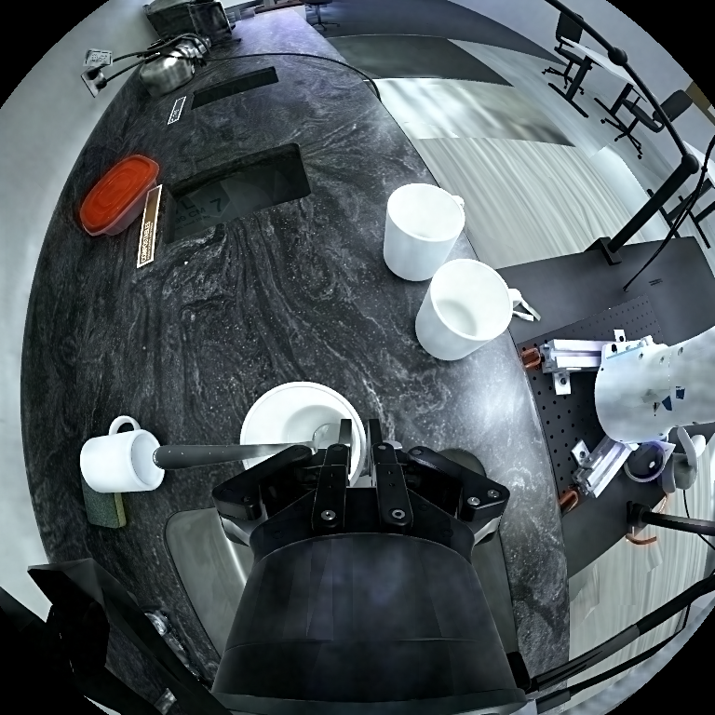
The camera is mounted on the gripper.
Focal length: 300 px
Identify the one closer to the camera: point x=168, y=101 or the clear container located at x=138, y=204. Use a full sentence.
Comparing point x=168, y=101 with the clear container located at x=138, y=204, the nearer to the camera is the clear container located at x=138, y=204.
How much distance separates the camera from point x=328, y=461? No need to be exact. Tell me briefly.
Point x=328, y=461 has a depth from the camera of 14 centimetres.
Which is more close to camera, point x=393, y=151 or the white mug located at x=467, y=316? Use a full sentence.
For point x=393, y=151 versus the white mug located at x=467, y=316, closer to the camera is the white mug located at x=467, y=316.
